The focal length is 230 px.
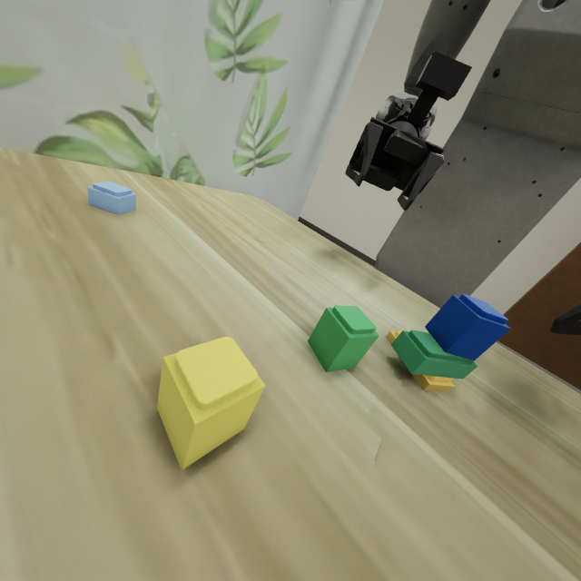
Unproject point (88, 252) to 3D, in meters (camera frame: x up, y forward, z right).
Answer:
(0.031, 0.188, -0.166)

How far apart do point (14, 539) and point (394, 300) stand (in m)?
0.37

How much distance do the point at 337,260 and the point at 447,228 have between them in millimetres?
208

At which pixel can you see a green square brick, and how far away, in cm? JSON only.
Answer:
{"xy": [353, 338], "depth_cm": 15.7}

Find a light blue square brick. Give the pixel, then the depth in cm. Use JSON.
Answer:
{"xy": [105, 195], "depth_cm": 24.6}

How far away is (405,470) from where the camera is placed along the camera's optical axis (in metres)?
0.13

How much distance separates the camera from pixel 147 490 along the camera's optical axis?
0.09 m

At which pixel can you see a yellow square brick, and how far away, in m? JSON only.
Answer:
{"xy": [225, 381], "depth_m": 0.090}

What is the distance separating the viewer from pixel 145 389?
0.387 ft

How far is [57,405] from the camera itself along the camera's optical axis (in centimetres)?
10.0

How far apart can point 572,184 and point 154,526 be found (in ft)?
1.83

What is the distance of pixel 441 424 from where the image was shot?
17.3cm

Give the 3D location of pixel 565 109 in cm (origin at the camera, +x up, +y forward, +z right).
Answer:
(23.5, 29.7, 35.7)

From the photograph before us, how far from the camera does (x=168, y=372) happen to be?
0.302 feet

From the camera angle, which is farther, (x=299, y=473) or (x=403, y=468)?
(x=403, y=468)

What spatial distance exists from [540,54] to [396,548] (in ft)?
1.69

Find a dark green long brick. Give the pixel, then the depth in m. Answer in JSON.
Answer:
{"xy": [412, 344], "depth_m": 0.191}

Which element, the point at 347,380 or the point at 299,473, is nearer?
the point at 299,473

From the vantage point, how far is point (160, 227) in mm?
269

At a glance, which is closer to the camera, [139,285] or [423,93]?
[139,285]

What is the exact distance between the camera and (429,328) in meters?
0.21

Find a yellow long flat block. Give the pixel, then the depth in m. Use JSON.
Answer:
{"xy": [439, 382], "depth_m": 0.200}
